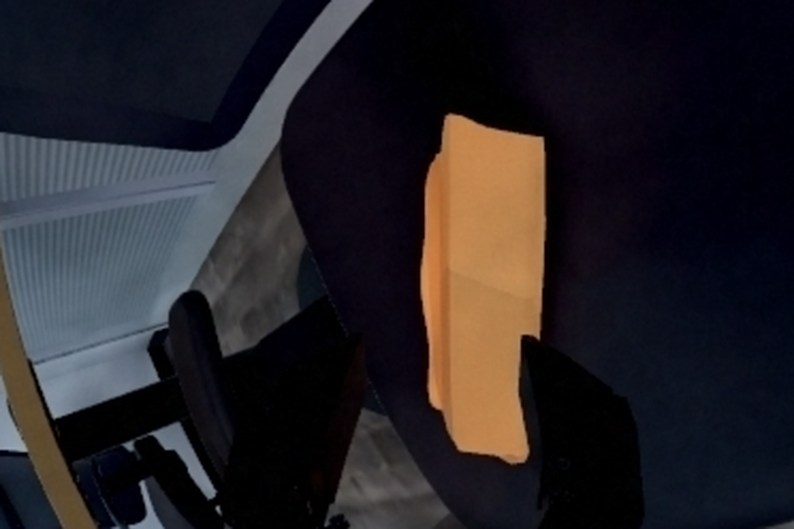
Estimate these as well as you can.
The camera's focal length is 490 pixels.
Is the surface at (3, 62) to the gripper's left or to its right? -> left
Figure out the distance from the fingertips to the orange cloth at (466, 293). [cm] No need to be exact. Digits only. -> 9
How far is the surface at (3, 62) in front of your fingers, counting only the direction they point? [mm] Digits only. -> 67
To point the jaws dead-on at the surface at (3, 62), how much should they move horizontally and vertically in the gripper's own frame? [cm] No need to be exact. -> left 30, then up 15
